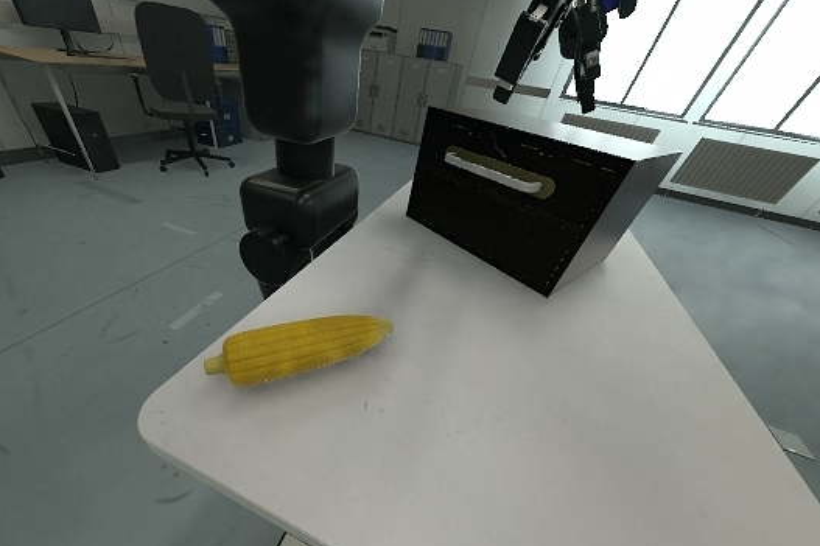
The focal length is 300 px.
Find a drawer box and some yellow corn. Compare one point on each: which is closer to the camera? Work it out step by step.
Drawer box: at (574, 204), depth ≈ 40.9 cm
Yellow corn: at (333, 336), depth ≈ 29.2 cm
Comparison: 29.2 < 40.9
Closer: yellow corn
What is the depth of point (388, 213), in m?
0.66
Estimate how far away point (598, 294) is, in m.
0.51
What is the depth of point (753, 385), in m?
1.49
